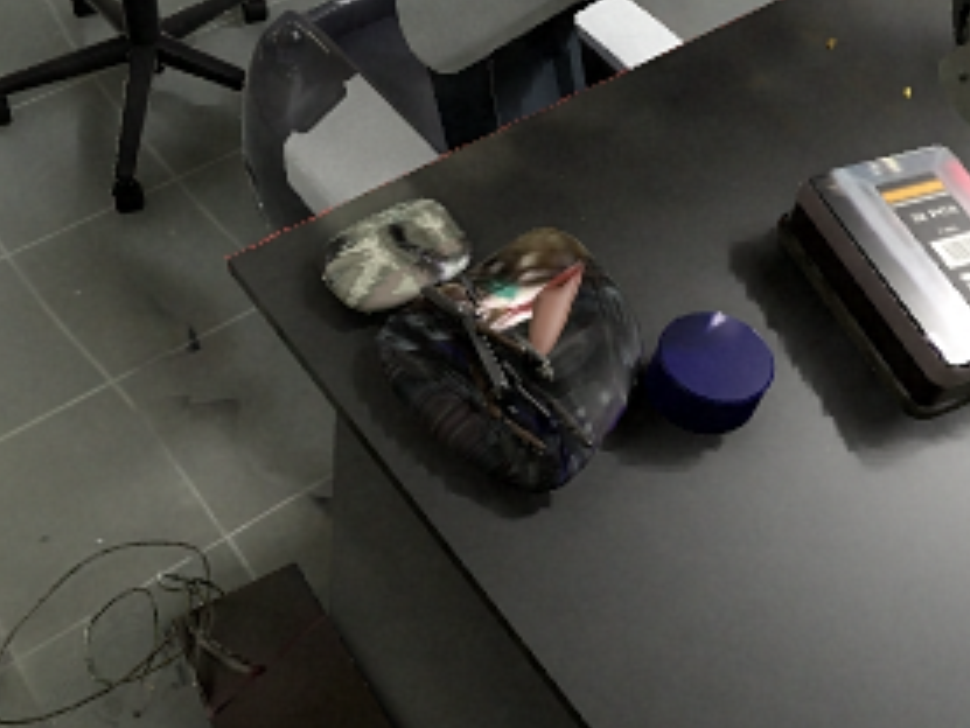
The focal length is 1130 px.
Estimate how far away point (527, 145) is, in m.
0.826
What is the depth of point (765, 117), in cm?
84.6
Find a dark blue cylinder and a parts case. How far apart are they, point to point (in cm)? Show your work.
Dark blue cylinder: at (709, 362), depth ≈ 66.8 cm
Parts case: at (884, 222), depth ≈ 71.7 cm
Offset in the image plane ≈ 15.4 cm
Depth offset = 71.7 - 66.8 = 4.9 cm
Total distance = sqrt(offset in the image plane^2 + depth offset^2) = sqrt(15.4^2 + 4.9^2) = 16.2 cm
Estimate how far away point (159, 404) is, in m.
1.628
